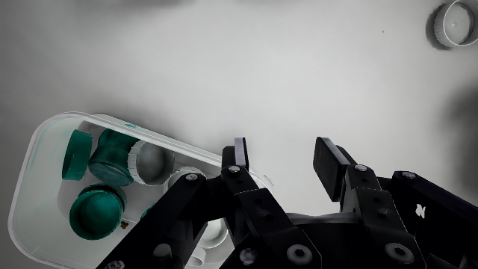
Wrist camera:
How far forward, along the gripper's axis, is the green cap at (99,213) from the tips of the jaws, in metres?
Approximately 0.042m.
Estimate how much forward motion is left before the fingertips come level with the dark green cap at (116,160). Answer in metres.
Around 0.034m forward.
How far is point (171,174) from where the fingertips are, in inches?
4.2in away.
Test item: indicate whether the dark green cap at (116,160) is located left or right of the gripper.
Left, I think.
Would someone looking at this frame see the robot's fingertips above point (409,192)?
Yes.
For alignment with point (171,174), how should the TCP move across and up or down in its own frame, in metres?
It's 0.082m left and 0.046m down.
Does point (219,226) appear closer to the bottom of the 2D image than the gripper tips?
Yes.
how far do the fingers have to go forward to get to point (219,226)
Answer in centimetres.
5.3cm ahead.
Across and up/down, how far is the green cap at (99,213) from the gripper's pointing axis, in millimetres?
Go 145mm left and 78mm down.
